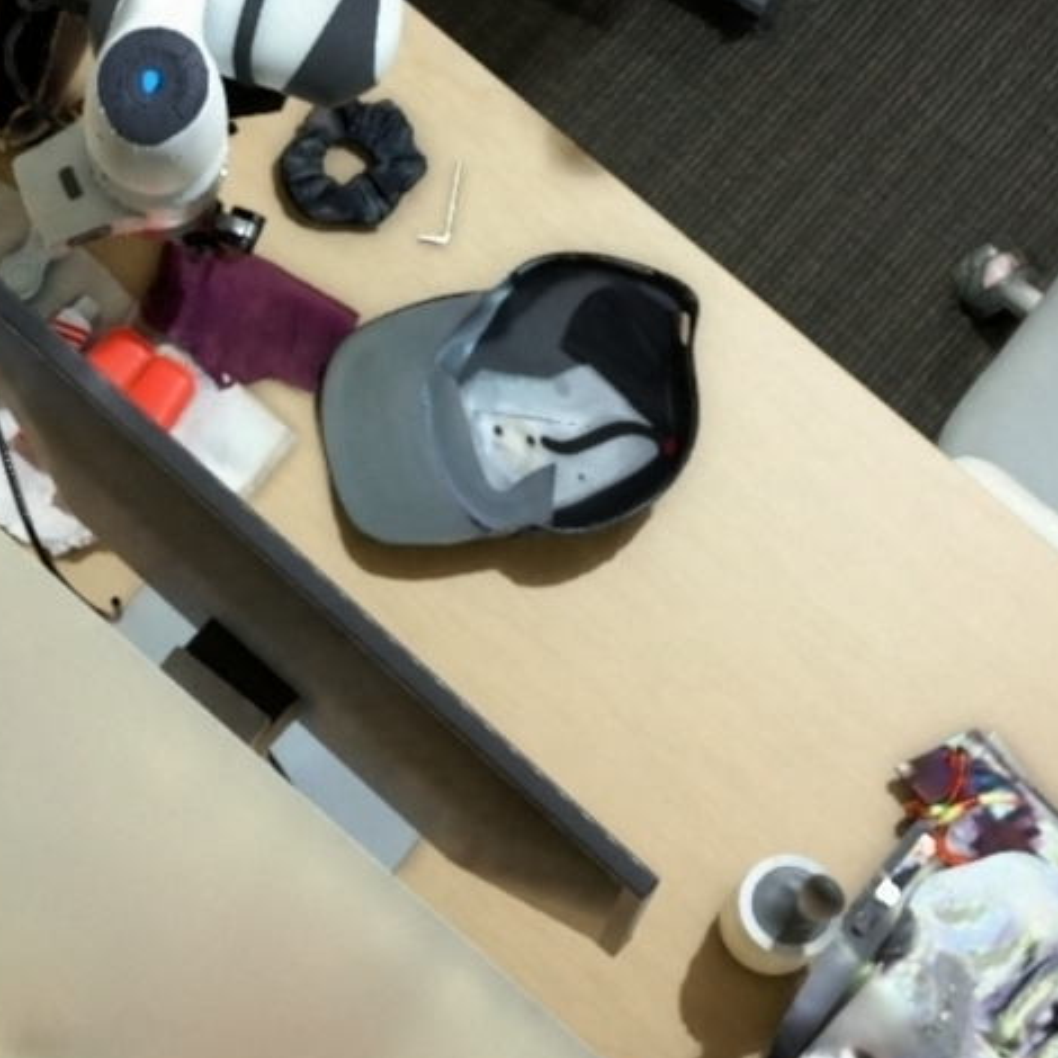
Q1. will need to grip the grey cap at (577, 437), how wide is it
[metres]
A1. The breadth of the grey cap at (577, 437) is about 0.18 metres.

Q2. what length is the grey cap at (577, 437)
[metres]
A2. Measured along its longest side, the grey cap at (577, 437) is about 0.25 metres.

Q3. Work out how far the grey cap at (577, 437) is from the camera's viewpoint. [metres]
A3. Relative to the camera, the grey cap at (577, 437) sits at a depth of 3.25 metres.

